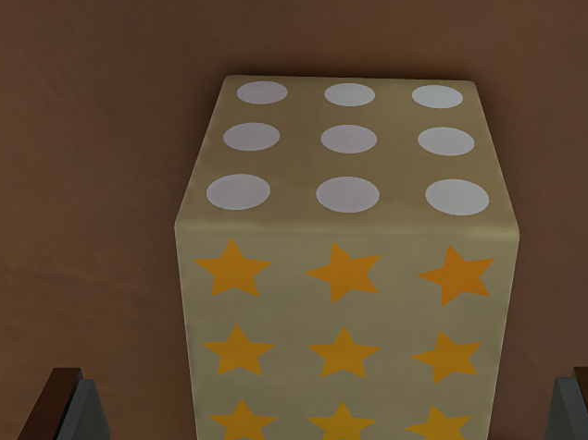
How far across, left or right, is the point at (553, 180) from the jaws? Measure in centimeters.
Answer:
That's 5.0 cm right.
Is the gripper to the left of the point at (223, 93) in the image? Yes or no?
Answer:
no
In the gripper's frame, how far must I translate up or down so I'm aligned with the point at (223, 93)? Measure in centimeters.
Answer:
It's 2.8 cm up.
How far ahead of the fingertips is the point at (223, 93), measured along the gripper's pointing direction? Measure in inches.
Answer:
The point at (223, 93): 2.1 in.
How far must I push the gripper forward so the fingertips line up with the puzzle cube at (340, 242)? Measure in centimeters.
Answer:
Something like 0.9 cm.
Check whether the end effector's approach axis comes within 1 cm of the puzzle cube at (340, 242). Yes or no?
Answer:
no
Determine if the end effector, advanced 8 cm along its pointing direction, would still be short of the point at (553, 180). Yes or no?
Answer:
no
